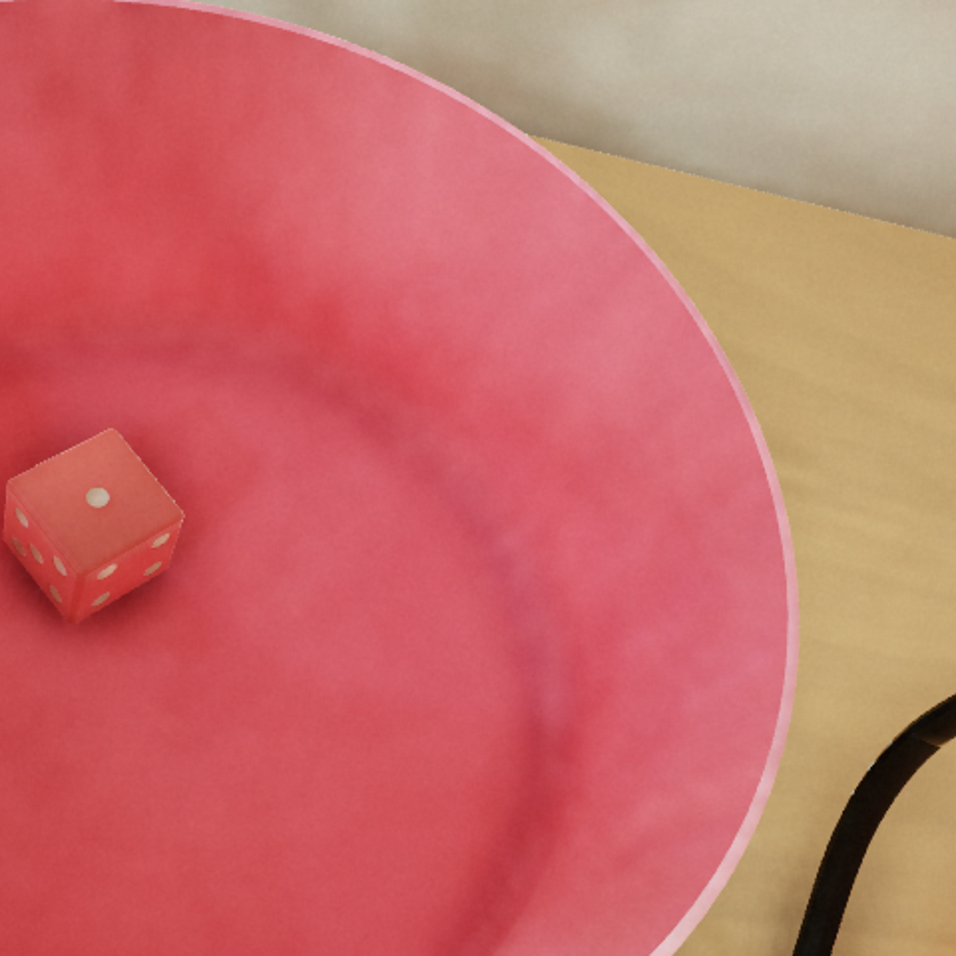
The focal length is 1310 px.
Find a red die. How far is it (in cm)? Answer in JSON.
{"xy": [74, 548], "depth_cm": 14.4}
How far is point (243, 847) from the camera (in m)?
0.149
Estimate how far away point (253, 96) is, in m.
0.157
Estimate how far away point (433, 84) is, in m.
0.155
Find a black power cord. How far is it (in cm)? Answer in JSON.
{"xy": [929, 729], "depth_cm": 14.7}
